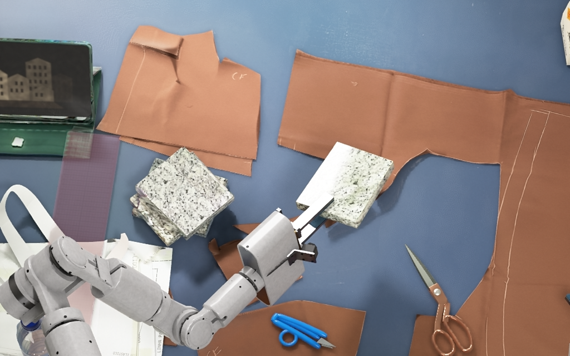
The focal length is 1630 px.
Measured across, the brown cut panel at pixel (x=217, y=99) comes to 0.27 m.
The span of the speckled slab at pixel (x=181, y=193) from edge to edge is 0.14 m.
Between the blue thread snips at pixel (x=306, y=329) and the translucent pink ruler at pixel (x=88, y=192), the distance is 0.48 m.
